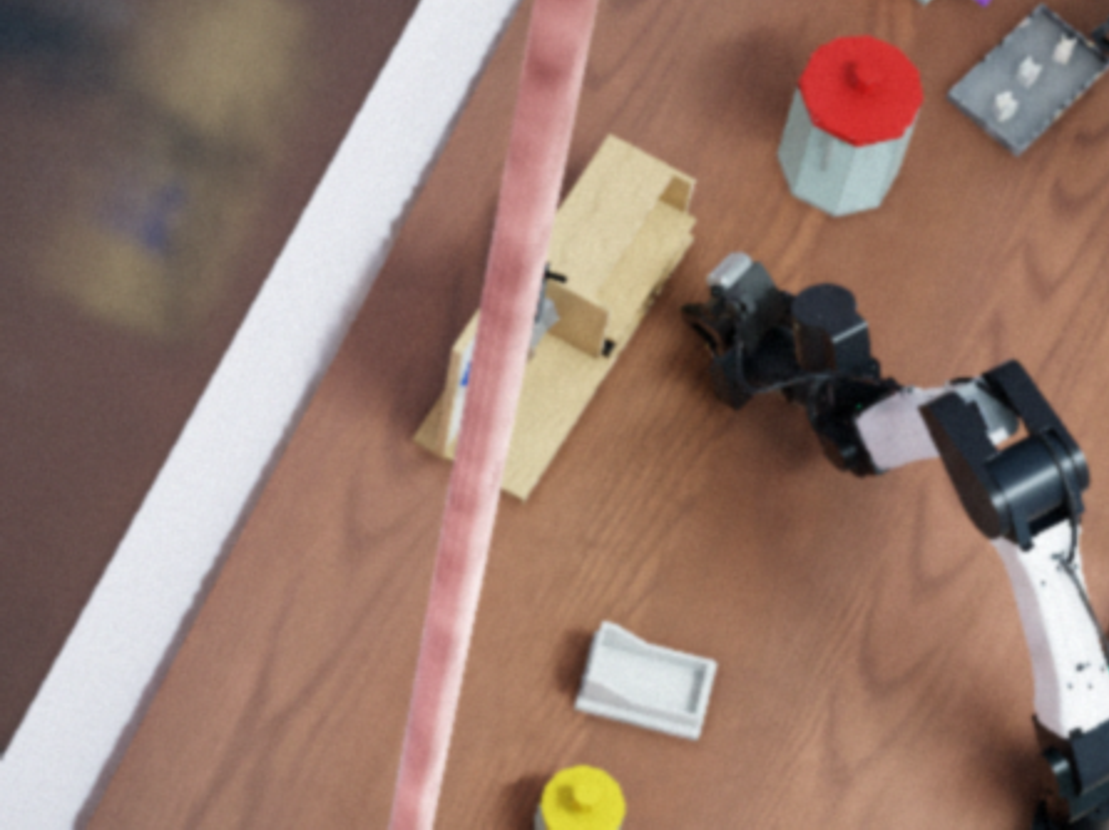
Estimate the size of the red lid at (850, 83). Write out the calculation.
Real span: about 10.8 cm
Endpoints: (808, 65), (917, 112)
Apparent span = sqrt((917 - 808)^2 + (112 - 65)^2) = 119 px
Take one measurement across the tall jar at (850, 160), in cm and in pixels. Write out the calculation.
Real span: about 11.1 cm
Endpoints: (783, 136), (894, 177)
Apparent span = sqrt((894 - 783)^2 + (177 - 136)^2) = 118 px
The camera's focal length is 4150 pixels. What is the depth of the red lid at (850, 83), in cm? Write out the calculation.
Depth = focal length * real span / apparent span = 4150 * 10.8 / 119 = 376.6 cm
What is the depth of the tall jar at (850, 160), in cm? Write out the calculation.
Depth = focal length * real span / apparent span = 4150 * 11.1 / 118 = 390.4 cm
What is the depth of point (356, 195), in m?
3.58
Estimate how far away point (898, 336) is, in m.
3.82
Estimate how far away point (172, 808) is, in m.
3.50
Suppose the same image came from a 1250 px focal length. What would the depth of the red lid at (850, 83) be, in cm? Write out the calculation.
Depth = focal length * real span / apparent span = 1250 * 10.8 / 119 = 113.4 cm
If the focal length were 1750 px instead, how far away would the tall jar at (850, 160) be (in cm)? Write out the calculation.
Depth = focal length * real span / apparent span = 1750 * 11.1 / 118 = 164.6 cm
